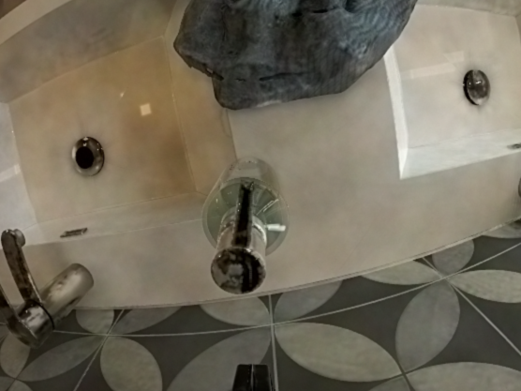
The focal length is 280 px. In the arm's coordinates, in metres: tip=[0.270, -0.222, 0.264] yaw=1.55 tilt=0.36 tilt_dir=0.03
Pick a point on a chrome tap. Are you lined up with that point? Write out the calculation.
Chrome tap: at (72, 281)
Where the gripper would land: (254, 221)
Error right in the image ≈ -0.251 m
Error up in the image ≈ -0.083 m
Image right, in the arm's axes = (cos(yaw), sin(yaw)) = (cos(1.55), sin(1.55)) = (0.021, 1.000)
Image up, in the arm's axes = (-sin(yaw), cos(yaw)) = (-1.000, 0.021)
Move = error right · image right + error up · image up = -0.251 · (0.021, 1.000) + (-0.083) · (-1.000, 0.021) = (0.078, -0.253) m
Target = tip + move = (0.270, -0.222) + (0.078, -0.253) = (0.348, -0.475) m
Length of the move = √(0.078² + (-0.253)²) = 0.265 m
Lined up (within 0.02 m)? 0.265 ≥ 0.02, so no
